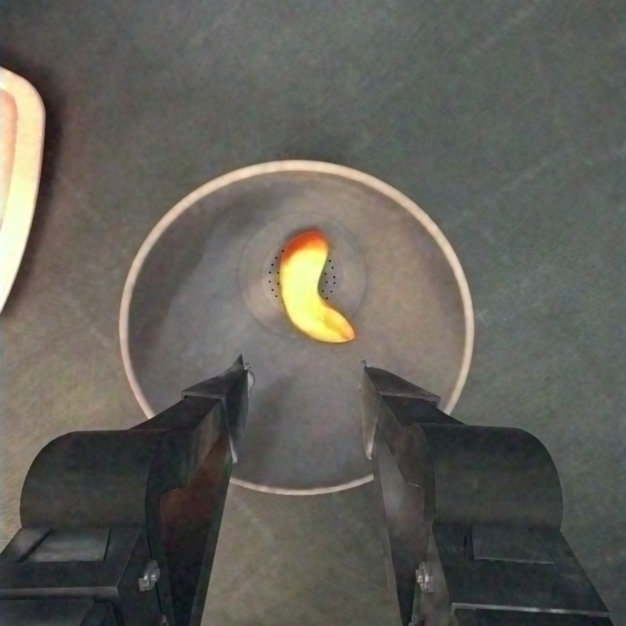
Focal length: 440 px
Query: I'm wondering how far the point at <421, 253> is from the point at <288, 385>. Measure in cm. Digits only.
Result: 10.4
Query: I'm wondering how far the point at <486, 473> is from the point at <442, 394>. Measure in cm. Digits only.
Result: 10.0
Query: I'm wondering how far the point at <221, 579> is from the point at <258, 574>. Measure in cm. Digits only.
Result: 2.9
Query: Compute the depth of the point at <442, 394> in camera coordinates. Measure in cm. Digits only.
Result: 16.5
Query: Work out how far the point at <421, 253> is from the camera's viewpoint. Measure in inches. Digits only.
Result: 6.9
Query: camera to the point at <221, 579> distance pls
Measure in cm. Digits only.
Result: 33.1
